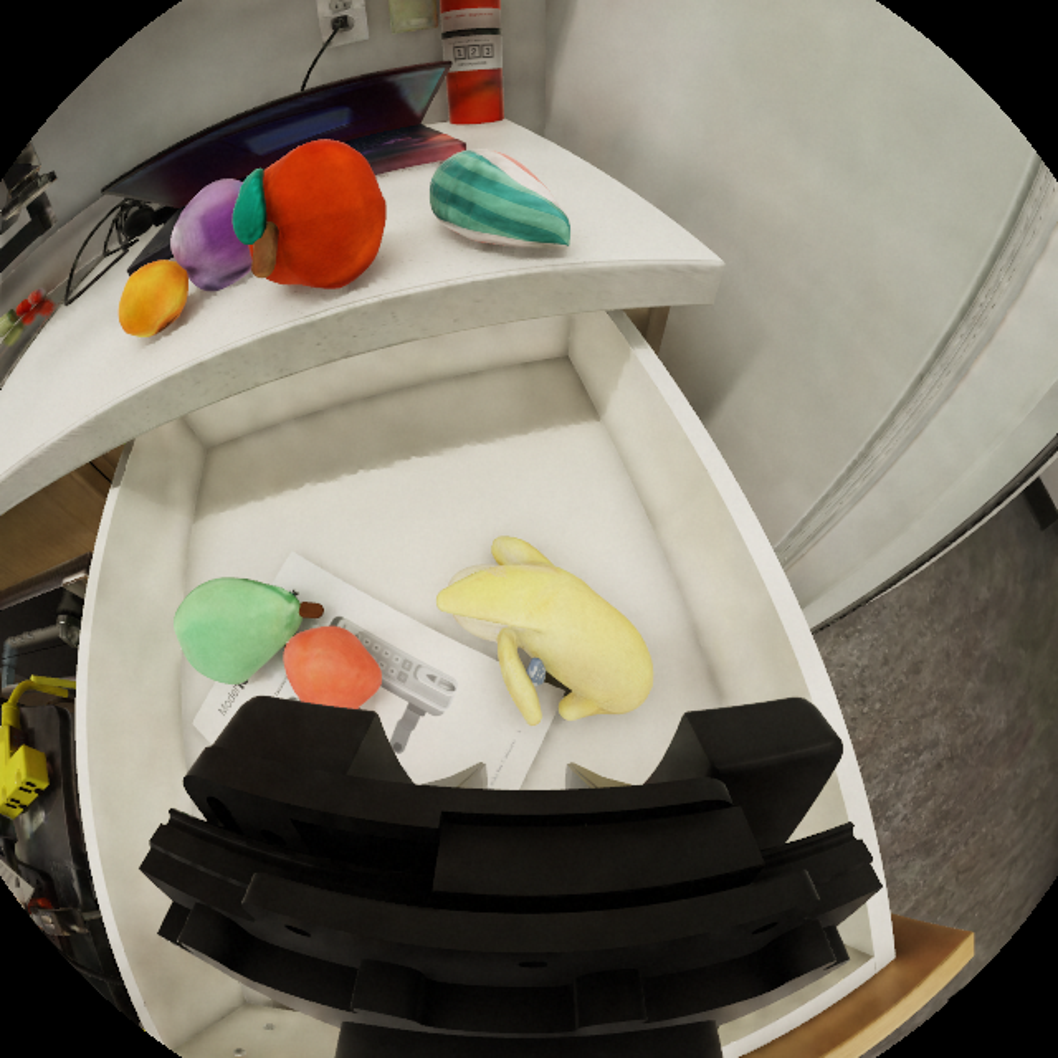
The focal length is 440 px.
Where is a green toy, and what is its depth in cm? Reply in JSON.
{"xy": [250, 633], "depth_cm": 21.2}
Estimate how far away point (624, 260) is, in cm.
18.8
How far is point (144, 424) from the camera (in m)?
0.175
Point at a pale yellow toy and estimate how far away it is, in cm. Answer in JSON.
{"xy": [559, 627], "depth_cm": 20.8}
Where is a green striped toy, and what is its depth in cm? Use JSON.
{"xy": [509, 214], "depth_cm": 16.2}
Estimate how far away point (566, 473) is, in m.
0.319
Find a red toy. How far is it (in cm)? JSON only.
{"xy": [334, 670], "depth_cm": 19.7}
